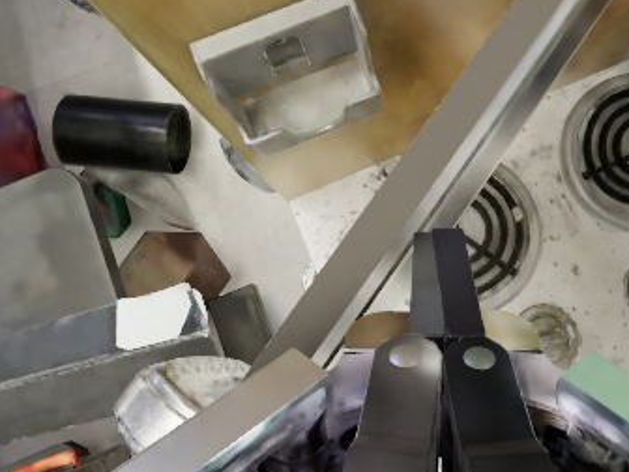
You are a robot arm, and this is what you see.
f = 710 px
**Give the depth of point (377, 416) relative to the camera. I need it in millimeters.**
104 mm

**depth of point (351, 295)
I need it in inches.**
5.6 in

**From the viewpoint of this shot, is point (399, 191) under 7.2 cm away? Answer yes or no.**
no

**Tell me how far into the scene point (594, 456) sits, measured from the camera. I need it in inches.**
4.2 in

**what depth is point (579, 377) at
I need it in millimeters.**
108 mm

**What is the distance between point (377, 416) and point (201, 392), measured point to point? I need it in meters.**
0.096 m

